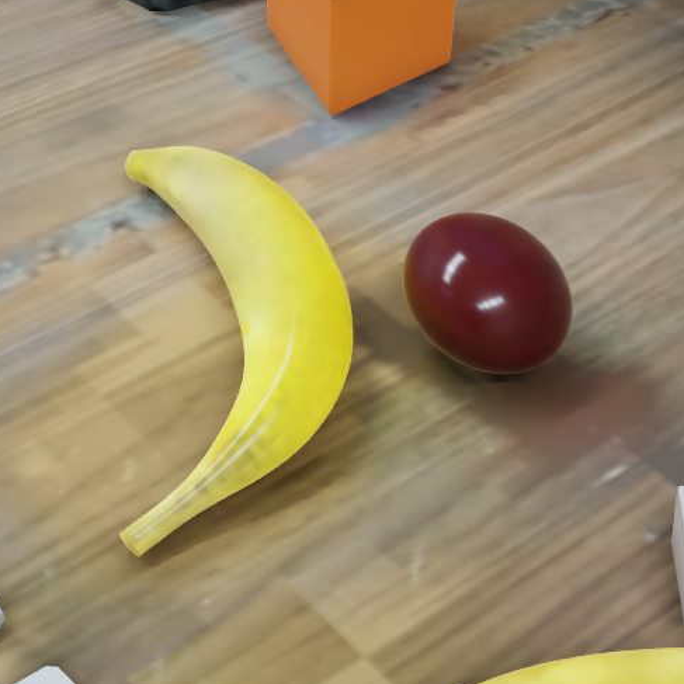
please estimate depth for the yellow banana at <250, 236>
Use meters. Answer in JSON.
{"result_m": 0.487}
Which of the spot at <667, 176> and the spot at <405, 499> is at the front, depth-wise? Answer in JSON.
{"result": "spot at <405, 499>"}
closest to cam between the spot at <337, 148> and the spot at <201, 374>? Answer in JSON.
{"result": "spot at <201, 374>"}
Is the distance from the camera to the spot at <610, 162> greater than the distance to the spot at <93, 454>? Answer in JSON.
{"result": true}
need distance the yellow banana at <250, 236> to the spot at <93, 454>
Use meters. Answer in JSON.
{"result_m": 0.082}
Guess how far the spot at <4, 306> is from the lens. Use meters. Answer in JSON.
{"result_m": 0.514}
